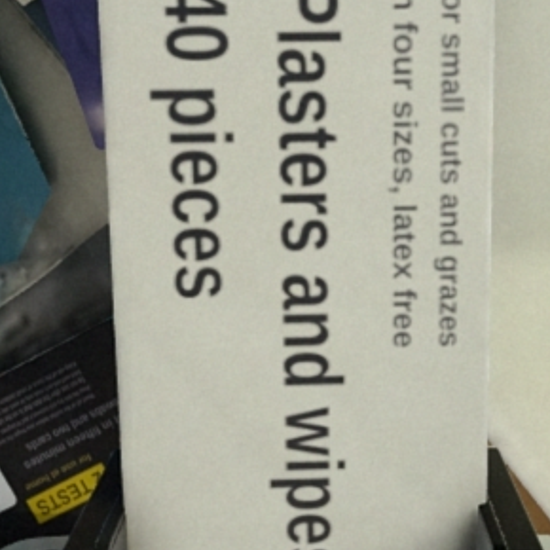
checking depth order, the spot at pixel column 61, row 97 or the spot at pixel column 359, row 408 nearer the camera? The spot at pixel column 359, row 408
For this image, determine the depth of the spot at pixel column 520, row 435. 24.6 cm
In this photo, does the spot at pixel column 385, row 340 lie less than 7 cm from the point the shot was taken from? No
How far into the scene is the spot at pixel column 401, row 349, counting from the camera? 12.9 cm
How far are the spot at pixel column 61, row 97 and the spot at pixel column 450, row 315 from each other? 31.6 cm
